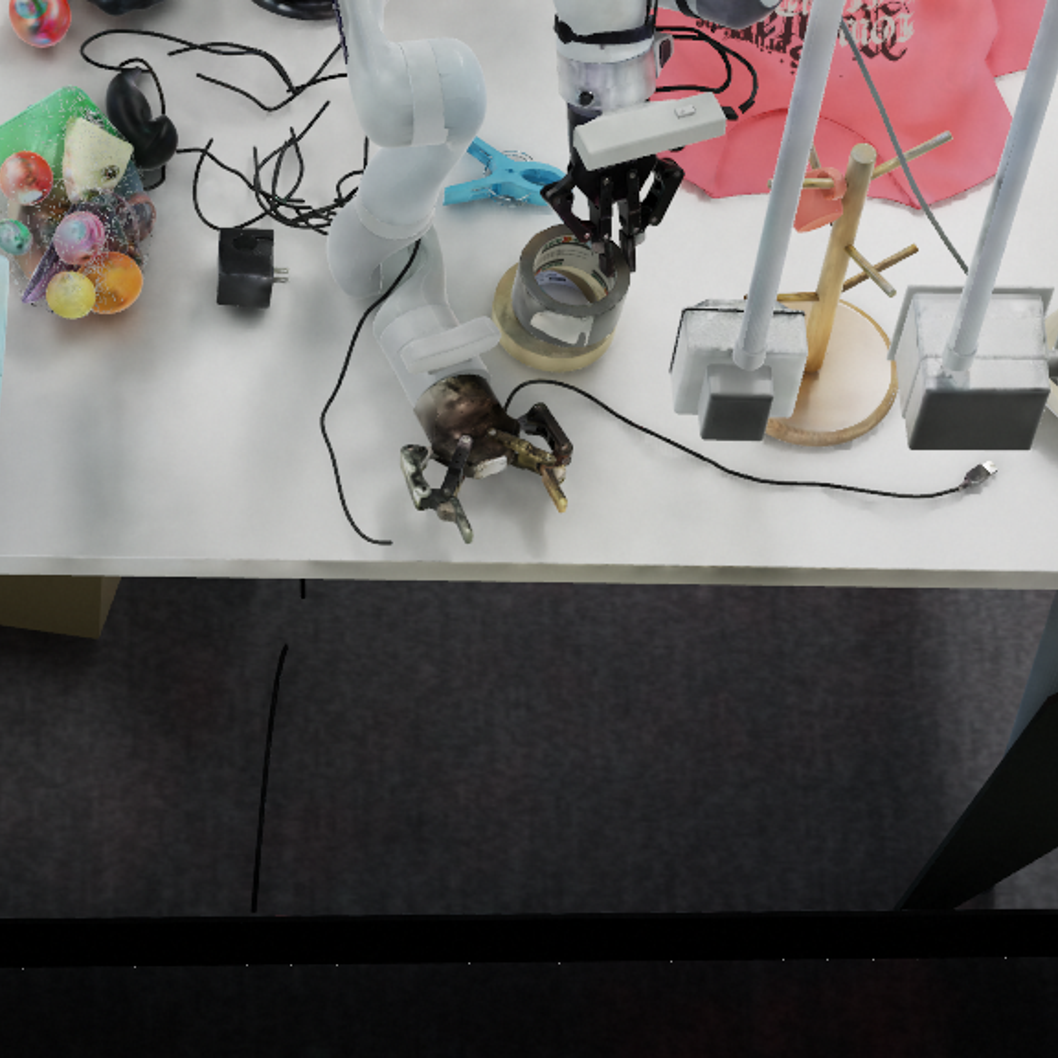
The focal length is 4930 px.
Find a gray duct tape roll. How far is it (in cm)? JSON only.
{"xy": [537, 307], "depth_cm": 445.5}
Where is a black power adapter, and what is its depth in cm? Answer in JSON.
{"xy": [236, 245], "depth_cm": 451.2}
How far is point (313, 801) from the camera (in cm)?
511.5
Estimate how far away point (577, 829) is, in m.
5.13
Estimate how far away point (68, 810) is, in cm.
508.1
